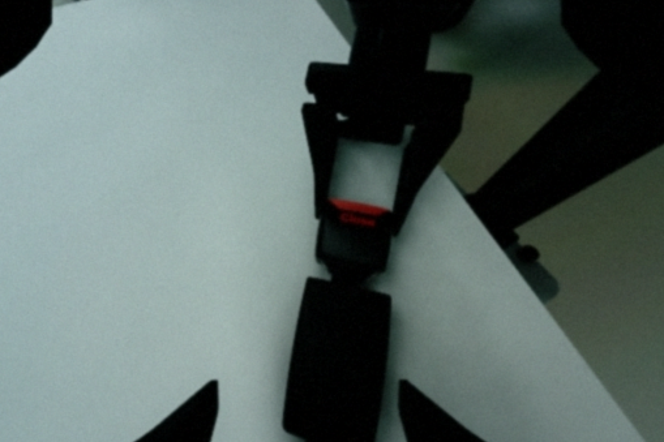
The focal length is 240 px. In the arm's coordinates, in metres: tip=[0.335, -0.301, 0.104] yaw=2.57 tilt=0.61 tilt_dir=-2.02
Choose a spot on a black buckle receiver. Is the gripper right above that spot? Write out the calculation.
Black buckle receiver: at (315, 412)
Going straight down, the gripper lands at: (312, 383)
Gap right in the image ≈ 0.001 m
Gap up in the image ≈ -0.011 m
Image right, in the arm's axes = (cos(yaw), sin(yaw)) = (cos(2.57), sin(2.57)) = (-0.841, 0.541)
Image up, in the arm's axes = (-sin(yaw), cos(yaw)) = (-0.541, -0.841)
Move = gap right × image right + gap up × image up = 0.001 × (-0.841, 0.541) + (-0.011) × (-0.541, -0.841) = (0.005, 0.010) m
Goal = tip + move = (0.335, -0.301) + (0.005, 0.010) = (0.340, -0.291) m
Distance to move = √(0.005² + 0.010²) = 0.011 m
Lined up (within 0.02 m)? 0.011 < 0.02, so yes
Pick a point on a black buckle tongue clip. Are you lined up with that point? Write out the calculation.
Black buckle tongue clip: at (346, 247)
Going straight down, the gripper lands at: (312, 383)
Gap right in the image ≈ 0.023 m
Gap up in the image ≈ 0.068 m
Image right, in the arm's axes = (cos(yaw), sin(yaw)) = (cos(2.57), sin(2.57)) = (-0.841, 0.541)
Image up, in the arm's axes = (-sin(yaw), cos(yaw)) = (-0.541, -0.841)
Move = gap right × image right + gap up × image up = 0.023 × (-0.841, 0.541) + 0.068 × (-0.541, -0.841) = (-0.056, -0.045) m
Goal = tip + move = (0.335, -0.301) + (-0.056, -0.045) = (0.279, -0.346) m
Distance to move = √((-0.056)² + (-0.045)²) = 0.072 m
Lined up (within 0.02 m)? 0.072 ≥ 0.02, so no
